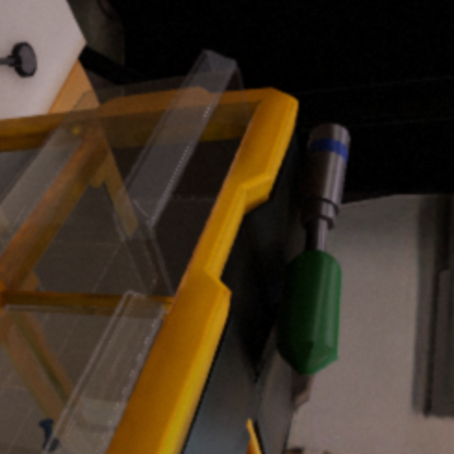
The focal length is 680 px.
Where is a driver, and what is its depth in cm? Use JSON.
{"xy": [317, 269], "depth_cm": 28.9}
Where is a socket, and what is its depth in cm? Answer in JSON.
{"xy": [319, 160], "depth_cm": 32.4}
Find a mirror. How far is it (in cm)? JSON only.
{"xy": [25, 69], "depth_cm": 63.9}
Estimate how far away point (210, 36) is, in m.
1.951
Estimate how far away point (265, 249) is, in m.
0.306
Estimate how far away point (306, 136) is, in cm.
191.1
